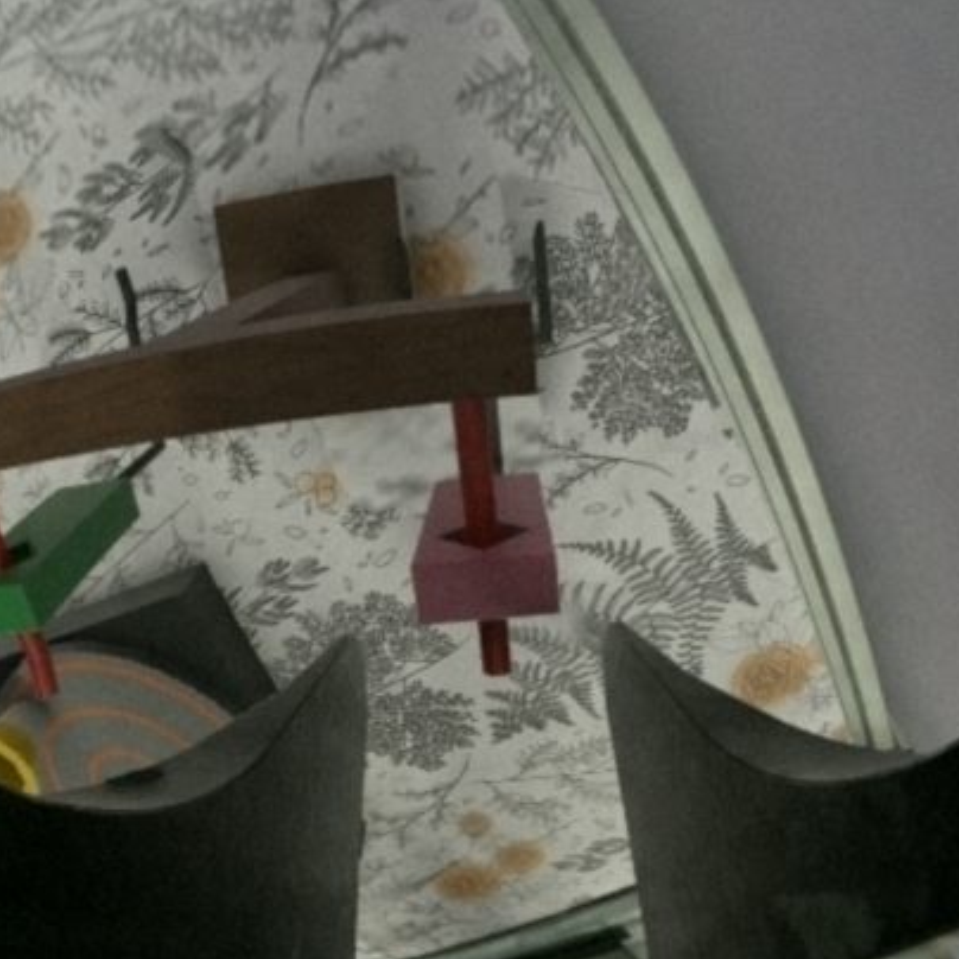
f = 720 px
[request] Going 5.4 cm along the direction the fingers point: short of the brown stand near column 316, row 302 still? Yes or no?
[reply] Yes
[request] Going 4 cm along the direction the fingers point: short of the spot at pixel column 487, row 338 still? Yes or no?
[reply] No
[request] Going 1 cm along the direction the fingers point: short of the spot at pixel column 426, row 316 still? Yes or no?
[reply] Yes
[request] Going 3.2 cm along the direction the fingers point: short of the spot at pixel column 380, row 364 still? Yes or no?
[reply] No
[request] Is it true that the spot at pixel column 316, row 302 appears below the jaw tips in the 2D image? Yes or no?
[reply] No.
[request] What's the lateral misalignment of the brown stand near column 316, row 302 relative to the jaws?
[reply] Maybe 44 mm to the left.
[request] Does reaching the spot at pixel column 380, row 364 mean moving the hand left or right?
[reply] Left.
